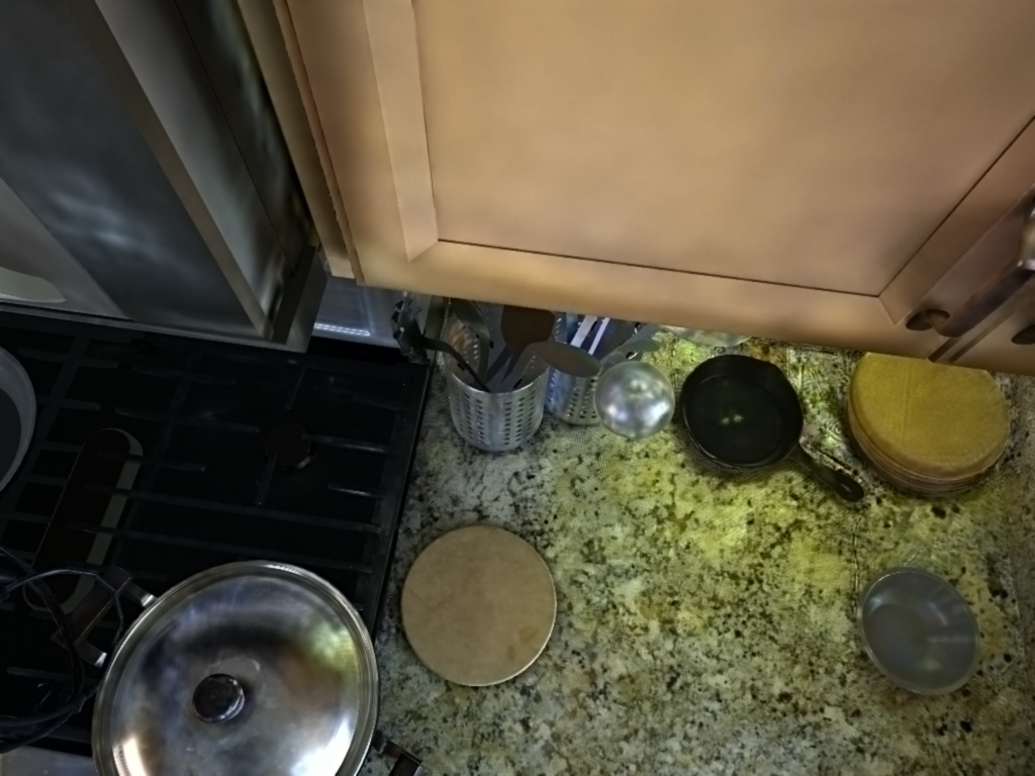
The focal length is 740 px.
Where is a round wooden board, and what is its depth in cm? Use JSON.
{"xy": [495, 621], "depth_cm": 84.4}
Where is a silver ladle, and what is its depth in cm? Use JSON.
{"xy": [640, 389], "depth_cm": 72.0}
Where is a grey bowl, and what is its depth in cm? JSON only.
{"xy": [891, 613], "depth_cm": 87.3}
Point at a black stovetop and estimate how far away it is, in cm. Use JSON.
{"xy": [409, 420], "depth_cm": 93.3}
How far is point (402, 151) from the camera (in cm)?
34.2
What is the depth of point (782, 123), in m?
0.30
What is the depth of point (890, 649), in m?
0.86
